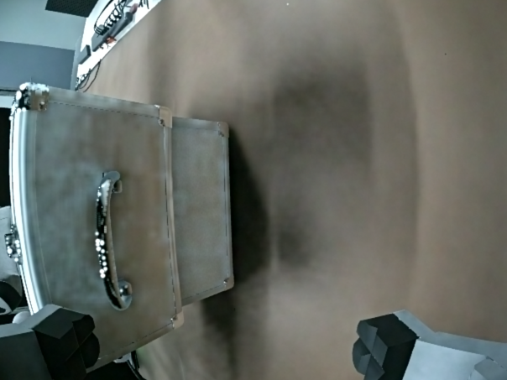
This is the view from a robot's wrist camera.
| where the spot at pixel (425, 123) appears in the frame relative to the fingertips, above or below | Above |
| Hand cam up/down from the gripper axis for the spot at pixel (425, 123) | Up |
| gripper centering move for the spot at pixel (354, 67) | Right by 12.8 cm, up by 15.6 cm |
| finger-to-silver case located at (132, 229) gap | 18.6 cm |
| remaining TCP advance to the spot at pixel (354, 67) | 18.9 cm |
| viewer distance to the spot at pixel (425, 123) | 20.6 cm |
